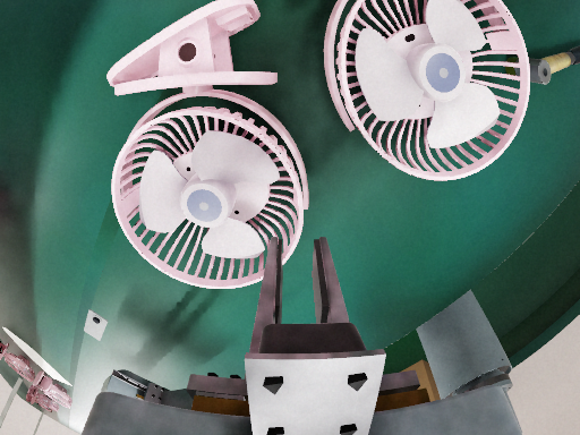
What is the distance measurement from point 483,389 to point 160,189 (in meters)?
0.245

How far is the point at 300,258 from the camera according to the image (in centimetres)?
30.7

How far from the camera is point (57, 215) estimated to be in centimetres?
28.2

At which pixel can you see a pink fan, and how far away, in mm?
[246,172], 210 mm

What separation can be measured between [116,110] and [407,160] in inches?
11.52

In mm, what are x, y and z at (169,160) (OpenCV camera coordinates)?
(-100, -47, 207)

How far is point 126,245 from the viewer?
30.3cm

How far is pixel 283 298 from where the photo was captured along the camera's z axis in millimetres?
342

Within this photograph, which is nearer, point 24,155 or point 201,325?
point 24,155

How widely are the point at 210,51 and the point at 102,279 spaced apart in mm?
364

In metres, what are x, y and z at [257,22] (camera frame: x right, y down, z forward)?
(-0.027, -0.161, 0.184)

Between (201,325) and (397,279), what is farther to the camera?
(201,325)

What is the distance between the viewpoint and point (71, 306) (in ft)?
1.266

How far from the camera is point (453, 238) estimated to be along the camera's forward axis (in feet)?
0.960

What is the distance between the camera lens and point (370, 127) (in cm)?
20.3

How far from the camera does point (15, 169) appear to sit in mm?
243

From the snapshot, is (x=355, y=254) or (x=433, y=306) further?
(x=433, y=306)

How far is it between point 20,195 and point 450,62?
0.533 metres
